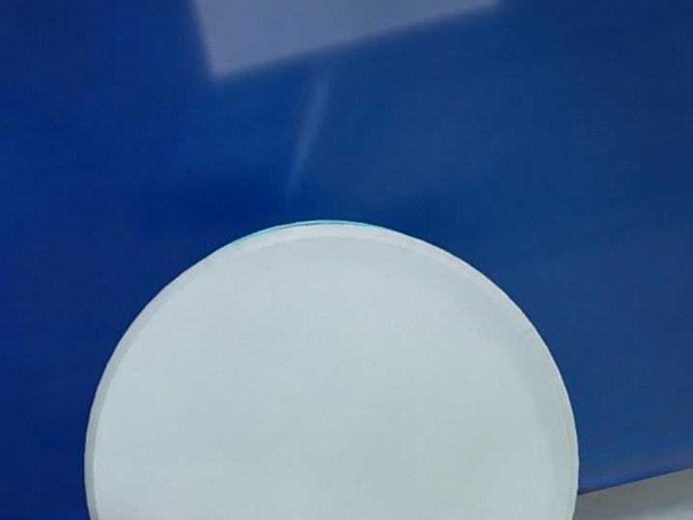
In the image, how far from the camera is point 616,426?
0.922 ft

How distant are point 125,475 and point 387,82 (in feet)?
0.604

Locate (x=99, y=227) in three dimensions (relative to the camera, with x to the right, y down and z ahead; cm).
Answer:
(-8.6, -1.1, 26.9)

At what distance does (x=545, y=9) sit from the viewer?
27.6 centimetres

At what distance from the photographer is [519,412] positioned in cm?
12.8

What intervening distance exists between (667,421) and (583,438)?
3.0 centimetres

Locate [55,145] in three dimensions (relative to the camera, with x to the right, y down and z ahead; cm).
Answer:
(-10.0, -3.9, 26.8)

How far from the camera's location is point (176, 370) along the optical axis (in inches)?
4.90

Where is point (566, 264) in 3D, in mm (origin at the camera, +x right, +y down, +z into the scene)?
(76, 2, 279)

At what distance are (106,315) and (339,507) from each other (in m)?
0.167

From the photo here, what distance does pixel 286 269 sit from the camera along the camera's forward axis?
125 mm

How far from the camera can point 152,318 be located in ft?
0.407

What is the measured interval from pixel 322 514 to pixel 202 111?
0.177 metres

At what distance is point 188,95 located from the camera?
10.63 inches

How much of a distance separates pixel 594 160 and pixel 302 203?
3.99 inches

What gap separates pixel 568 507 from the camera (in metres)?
0.129

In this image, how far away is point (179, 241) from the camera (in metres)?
0.271
